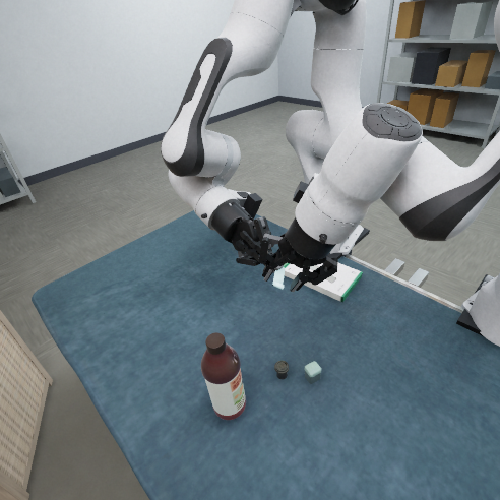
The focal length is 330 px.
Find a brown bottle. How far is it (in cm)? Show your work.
Location: (226, 370)
Edge pixels: (207, 387), (241, 378)
Apparent span = √((241 - 207)² + (387 - 378)²) = 35 px
Physical span ≈ 5.9 cm
Depth = focal length · physical span / apparent span = 330 · 5.9 / 35 = 55.6 cm
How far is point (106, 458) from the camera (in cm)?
125.7
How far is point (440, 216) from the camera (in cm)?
39.6
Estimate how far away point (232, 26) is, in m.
0.598
